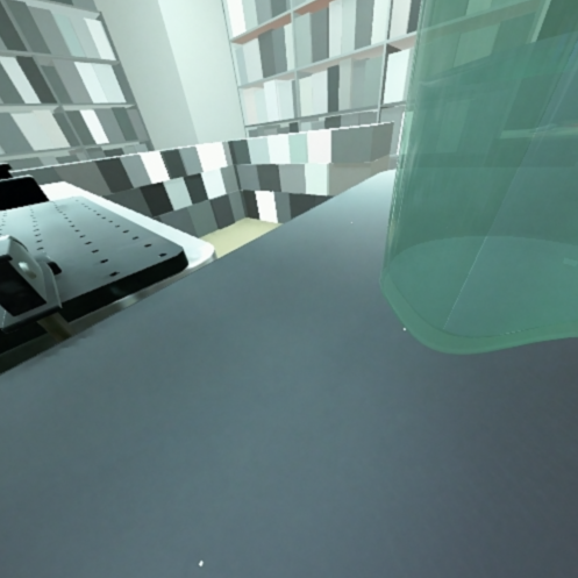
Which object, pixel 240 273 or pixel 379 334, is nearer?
pixel 379 334

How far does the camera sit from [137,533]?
49mm

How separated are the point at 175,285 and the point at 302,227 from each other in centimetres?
10.7

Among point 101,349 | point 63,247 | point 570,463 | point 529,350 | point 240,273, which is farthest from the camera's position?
point 63,247

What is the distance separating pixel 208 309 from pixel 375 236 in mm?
120

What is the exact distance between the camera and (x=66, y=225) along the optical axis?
25.2 centimetres

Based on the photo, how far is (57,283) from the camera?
0.136 meters

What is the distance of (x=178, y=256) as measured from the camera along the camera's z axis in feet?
0.504

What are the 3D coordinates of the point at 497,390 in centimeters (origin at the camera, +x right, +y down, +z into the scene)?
(6.0, 2.9, 6.5)

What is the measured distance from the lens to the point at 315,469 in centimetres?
5.5

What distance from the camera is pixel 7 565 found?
4.7 cm

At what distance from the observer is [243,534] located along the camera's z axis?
0.155 ft

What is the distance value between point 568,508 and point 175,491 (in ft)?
0.276

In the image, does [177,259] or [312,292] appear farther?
[177,259]

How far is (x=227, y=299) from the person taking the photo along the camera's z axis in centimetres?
11.4

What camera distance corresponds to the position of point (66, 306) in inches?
4.69

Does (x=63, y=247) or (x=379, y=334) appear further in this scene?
(x=63, y=247)

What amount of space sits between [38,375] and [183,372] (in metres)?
0.059

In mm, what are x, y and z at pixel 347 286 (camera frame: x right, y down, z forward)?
(29, -2, 112)

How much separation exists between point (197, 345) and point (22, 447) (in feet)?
0.174

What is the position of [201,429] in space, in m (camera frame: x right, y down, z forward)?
(-0.025, 0.040, 0.065)

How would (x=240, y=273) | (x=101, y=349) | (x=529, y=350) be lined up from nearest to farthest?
(x=529, y=350) < (x=101, y=349) < (x=240, y=273)

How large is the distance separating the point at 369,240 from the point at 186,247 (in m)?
0.151
